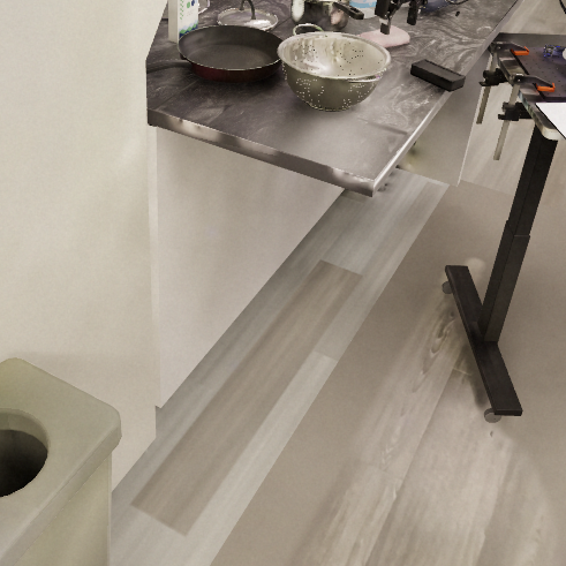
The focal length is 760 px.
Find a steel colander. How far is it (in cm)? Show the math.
Location: (329, 83)
Opposite edges: (280, 58), (378, 82)
Span in the image = sqrt((378 - 280)^2 + (82 - 58)^2) = 101 px
Actual span: about 21.4 cm
Distance from the camera = focal length * actual span / span in the image = 760 * 21.4 / 101 = 161.0 cm
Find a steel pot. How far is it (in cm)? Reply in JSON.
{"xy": [333, 13], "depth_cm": 198.0}
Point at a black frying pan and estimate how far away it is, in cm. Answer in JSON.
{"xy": [257, 51], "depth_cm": 191.3}
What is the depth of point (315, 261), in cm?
289.7
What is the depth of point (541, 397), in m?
2.369
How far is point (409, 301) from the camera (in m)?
2.722
